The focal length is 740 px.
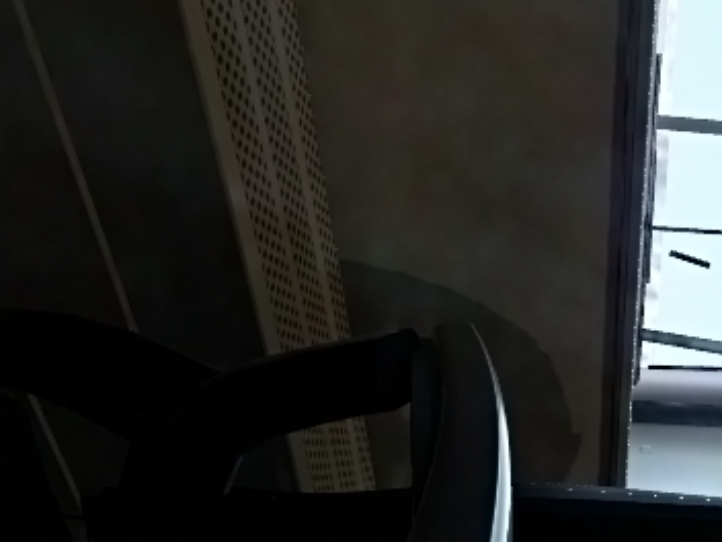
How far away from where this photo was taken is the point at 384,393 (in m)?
0.28

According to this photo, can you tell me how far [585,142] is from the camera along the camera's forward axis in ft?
1.31

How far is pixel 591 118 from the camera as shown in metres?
0.39

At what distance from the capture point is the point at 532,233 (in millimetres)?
441

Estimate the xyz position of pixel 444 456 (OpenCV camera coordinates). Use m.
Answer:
(0.022, 0.042, 0.171)

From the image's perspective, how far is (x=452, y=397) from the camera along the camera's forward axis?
21.8 centimetres

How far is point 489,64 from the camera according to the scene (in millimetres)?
396

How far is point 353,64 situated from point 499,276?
0.509 ft

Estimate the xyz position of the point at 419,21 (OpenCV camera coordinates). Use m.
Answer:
(0.037, -0.133, 0.397)

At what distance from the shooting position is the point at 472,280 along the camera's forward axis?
473 mm

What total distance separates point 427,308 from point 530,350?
0.07m

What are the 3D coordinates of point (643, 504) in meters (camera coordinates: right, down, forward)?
(0.113, 0.092, 0.276)

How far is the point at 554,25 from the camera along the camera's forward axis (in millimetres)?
373

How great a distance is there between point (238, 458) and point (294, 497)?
0.093 ft

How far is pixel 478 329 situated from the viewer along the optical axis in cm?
49.2
